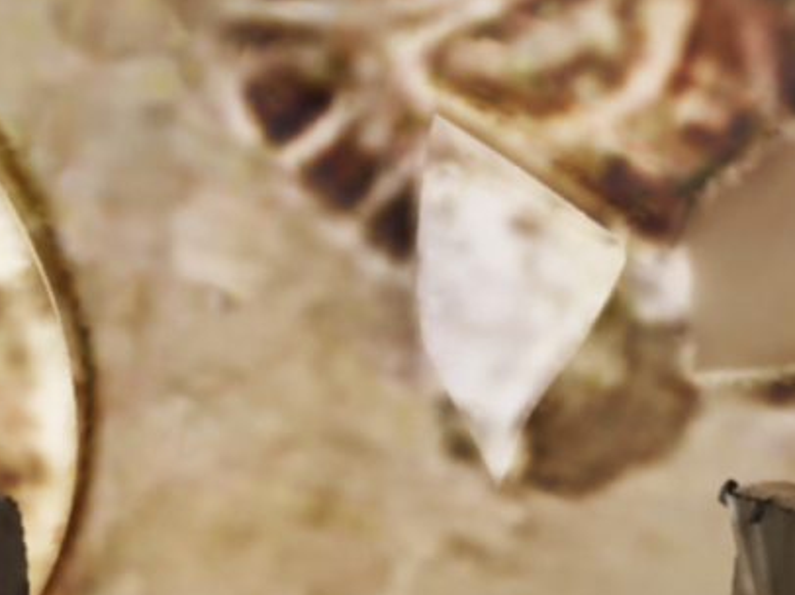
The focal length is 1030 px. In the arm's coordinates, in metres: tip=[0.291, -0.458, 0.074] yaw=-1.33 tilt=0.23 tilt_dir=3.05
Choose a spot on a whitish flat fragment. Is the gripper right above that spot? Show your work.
Whitish flat fragment: pixel (500, 226)
Where the gripper would land: (480, 199)
Error right in the image ≈ 0.003 m
Error up in the image ≈ -0.004 m
Image right, in the arm's axes = (cos(yaw), sin(yaw)) = (cos(-1.33), sin(-1.33)) = (0.238, -0.971)
Image up, in the arm's axes = (-sin(yaw), cos(yaw)) = (0.971, 0.238)
Move = error right × image right + error up × image up = 0.003 × (0.238, -0.971) + (-0.004) × (0.971, 0.238) = (-0.003, -0.004) m
Goal = tip + move = (0.291, -0.458) + (-0.003, -0.004) = (0.288, -0.462) m
Distance to move = √((-0.003)² + (-0.004)²) = 0.005 m
Lined up (within 0.02 m)? 0.005 < 0.02, so yes
